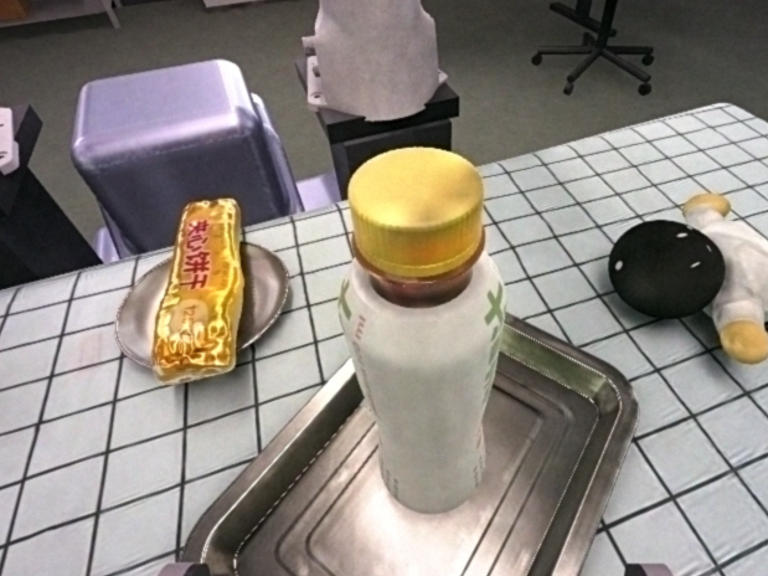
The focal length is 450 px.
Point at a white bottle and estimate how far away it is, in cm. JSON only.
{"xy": [422, 363], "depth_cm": 14.1}
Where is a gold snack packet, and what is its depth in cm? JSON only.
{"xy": [196, 270], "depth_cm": 31.7}
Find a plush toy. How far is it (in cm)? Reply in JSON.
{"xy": [704, 270], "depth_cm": 31.1}
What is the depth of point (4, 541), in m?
0.253
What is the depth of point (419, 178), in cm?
12.8
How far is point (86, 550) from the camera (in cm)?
24.9
